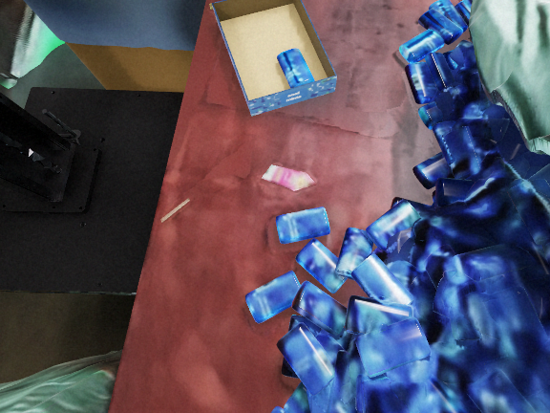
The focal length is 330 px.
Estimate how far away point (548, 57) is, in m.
0.265
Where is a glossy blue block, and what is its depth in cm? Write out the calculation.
Location: (283, 297)
Endpoints: (267, 283), (282, 311)
Size in pixels = sqrt((282 - 267)^2 + (311 - 283)^2) = 32 px
Actual size ≈ 3.6 cm
Distance from the camera = focal length * actual size / size in pixels = 330 * 3.6 / 32 = 37.1 cm
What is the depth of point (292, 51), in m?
0.478
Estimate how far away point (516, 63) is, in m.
0.284
